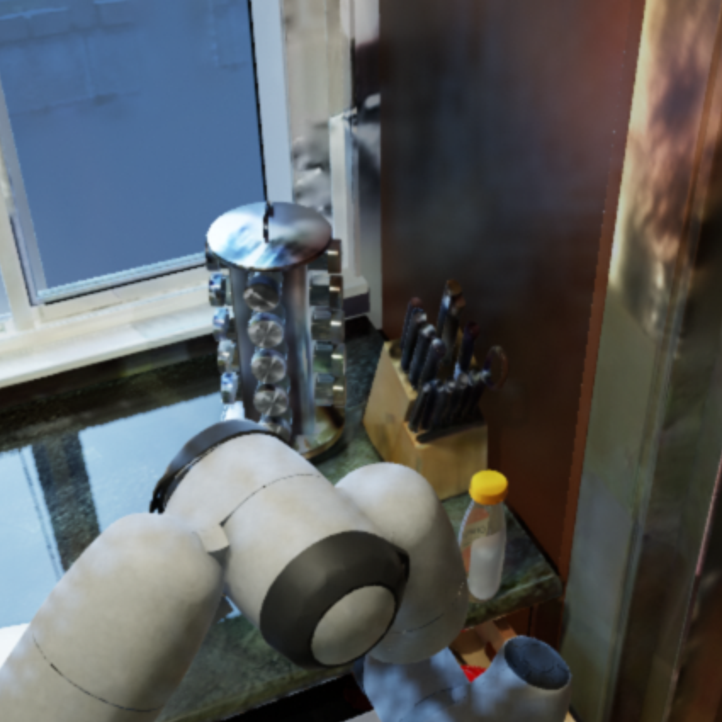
Query: Say how far the spot at pixel (x=508, y=704) is from the wooden knife block at (x=435, y=394). Answer in cm. Answer in a sentence.
Result: The distance of the spot at pixel (x=508, y=704) from the wooden knife block at (x=435, y=394) is about 45 cm.
Query: If you measured straight from the spot at pixel (x=189, y=615) to the spot at pixel (x=522, y=685) with a ruler, what would you get in cm? Answer in a sentence.
Result: The distance from the spot at pixel (x=189, y=615) to the spot at pixel (x=522, y=685) is 45 cm.
Query: Estimate depth: the spot at pixel (x=325, y=585). Answer in cm. Answer in a sentence.
Result: From the viewpoint of this photo, the spot at pixel (x=325, y=585) is 77 cm away.
